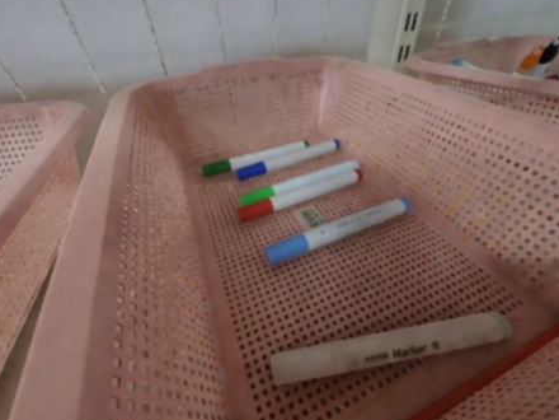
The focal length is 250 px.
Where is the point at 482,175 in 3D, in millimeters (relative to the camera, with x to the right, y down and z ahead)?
(144, -27, 178)

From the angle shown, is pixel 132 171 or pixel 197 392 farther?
pixel 132 171

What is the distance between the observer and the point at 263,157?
283 mm

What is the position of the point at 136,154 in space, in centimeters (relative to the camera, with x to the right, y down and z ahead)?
(-9.9, -4.0, 17.2)

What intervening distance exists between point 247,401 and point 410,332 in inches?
3.56

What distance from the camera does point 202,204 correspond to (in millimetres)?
244

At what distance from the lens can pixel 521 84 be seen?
202 mm

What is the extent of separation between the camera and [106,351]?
75mm

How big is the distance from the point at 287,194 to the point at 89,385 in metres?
0.179

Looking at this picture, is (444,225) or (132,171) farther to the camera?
(444,225)

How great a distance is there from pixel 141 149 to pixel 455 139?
24.0 centimetres

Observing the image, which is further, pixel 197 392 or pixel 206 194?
pixel 206 194

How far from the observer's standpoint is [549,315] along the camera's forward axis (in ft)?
0.501

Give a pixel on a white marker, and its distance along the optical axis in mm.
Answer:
(316, 239), 189 mm

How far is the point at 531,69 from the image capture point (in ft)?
1.021

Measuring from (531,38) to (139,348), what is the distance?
0.574 meters

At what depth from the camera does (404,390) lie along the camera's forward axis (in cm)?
13.1

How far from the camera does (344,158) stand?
290 mm
